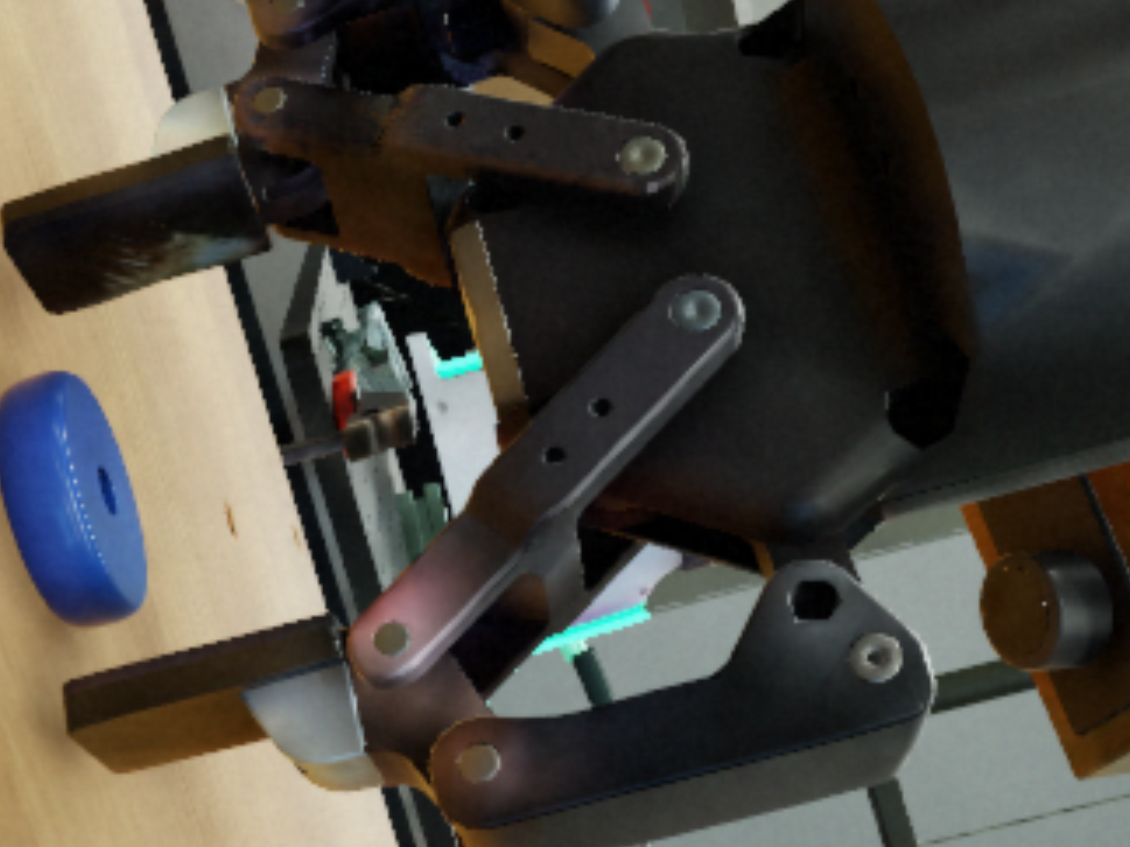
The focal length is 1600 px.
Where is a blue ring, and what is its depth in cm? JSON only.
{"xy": [71, 537], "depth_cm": 22.1}
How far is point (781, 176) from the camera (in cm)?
21.6
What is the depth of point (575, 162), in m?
0.216
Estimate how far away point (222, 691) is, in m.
0.204
